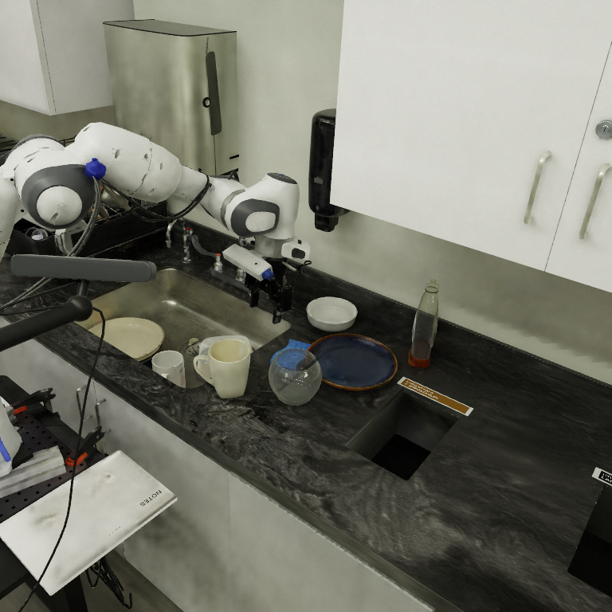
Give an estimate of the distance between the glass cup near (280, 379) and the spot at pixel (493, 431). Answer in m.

About 0.48 m.

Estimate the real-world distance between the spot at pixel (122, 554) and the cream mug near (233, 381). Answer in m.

They're about 0.89 m apart.

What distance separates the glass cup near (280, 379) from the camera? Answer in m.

It's 1.24 m away.

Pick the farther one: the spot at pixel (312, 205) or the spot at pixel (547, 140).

The spot at pixel (312, 205) is further.

